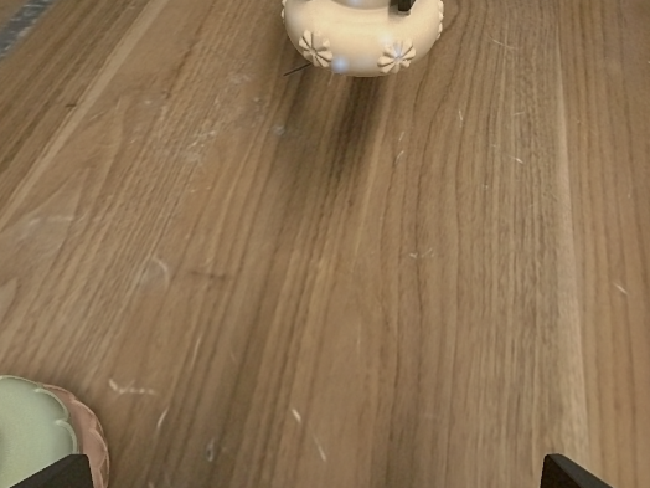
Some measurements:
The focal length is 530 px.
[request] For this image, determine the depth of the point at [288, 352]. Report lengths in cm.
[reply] 23.2 cm
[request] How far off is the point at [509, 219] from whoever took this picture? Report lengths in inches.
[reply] 10.7 in
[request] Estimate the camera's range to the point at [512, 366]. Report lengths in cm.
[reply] 22.8 cm
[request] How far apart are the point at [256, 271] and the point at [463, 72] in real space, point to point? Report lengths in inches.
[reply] 7.7 in
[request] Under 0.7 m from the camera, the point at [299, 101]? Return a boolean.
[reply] true
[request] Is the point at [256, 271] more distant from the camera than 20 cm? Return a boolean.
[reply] true
